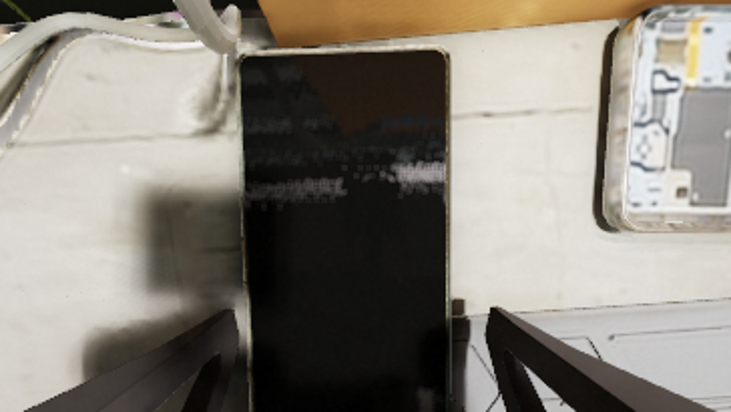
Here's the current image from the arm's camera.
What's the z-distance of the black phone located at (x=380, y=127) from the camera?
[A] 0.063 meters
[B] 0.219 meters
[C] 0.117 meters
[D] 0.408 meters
C
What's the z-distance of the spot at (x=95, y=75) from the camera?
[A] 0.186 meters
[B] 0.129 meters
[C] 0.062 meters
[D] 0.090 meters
B
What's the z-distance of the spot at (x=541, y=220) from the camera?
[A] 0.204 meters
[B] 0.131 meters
B
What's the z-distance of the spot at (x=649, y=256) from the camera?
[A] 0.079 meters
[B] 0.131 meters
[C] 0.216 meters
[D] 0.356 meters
B
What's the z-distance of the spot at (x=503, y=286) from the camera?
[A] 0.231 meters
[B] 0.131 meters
B
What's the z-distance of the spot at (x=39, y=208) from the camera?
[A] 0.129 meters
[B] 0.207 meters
A
